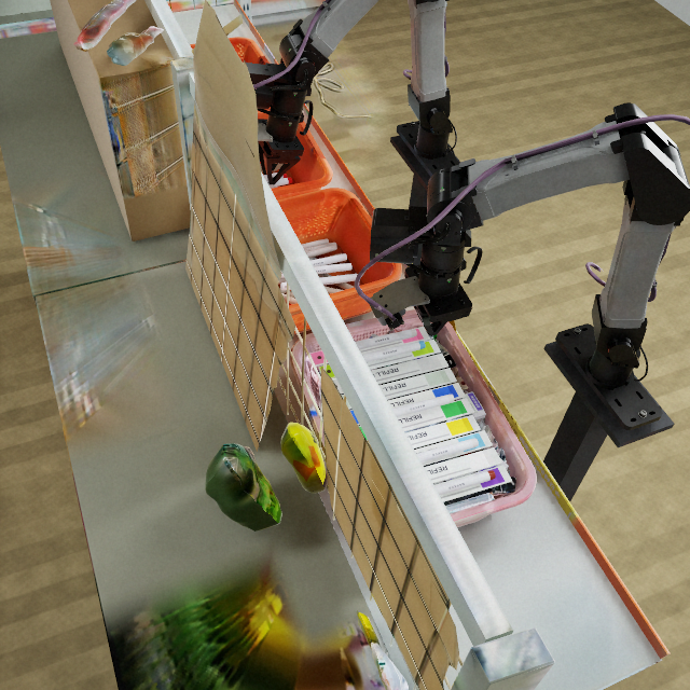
Roughly how far is the spot at pixel 625,389 from the long flat packet at 387,373 in the actual scene?
(1) 38.0 centimetres
(2) 26.5 centimetres
Answer: (1)
Could you work out the distance between the long flat white box at 405,385 and the tall cardboard sheet at 226,225?
(1) 33.8 centimetres
(2) 72.7 centimetres
(3) 156.4 centimetres
(4) 15.7 centimetres
Answer: (1)
How far does the tall cardboard sheet at 226,225 lie from the point of view of this shot?
(1) 105.9 centimetres
(2) 219.2 centimetres
(3) 73.6 centimetres
(4) 152.4 centimetres
Answer: (1)
How far is the spot at pixel 472,442 located from the spot at pixel 663,220?
(1) 284.5 centimetres
(2) 72.7 centimetres
(3) 143.8 centimetres
(4) 36.8 centimetres
Answer: (4)
How much distance separates the camera from the pink basket at 495,422?
(1) 223.3 centimetres
(2) 154.5 centimetres
(3) 107.0 centimetres
Answer: (3)
Camera distance of the spot at pixel 472,442?
(1) 43.9 centimetres
(2) 158.3 centimetres
(3) 103.2 centimetres
(4) 67.3 centimetres
Answer: (3)
Which of the two, the long flat packet at 387,373 or the spot at pixel 318,57, is further from the camera?
(1) the long flat packet at 387,373
(2) the spot at pixel 318,57
Answer: (2)
Let me know the depth of the long flat white box at 405,385.
(1) 54.9 centimetres
(2) 110.6 centimetres
Answer: (2)
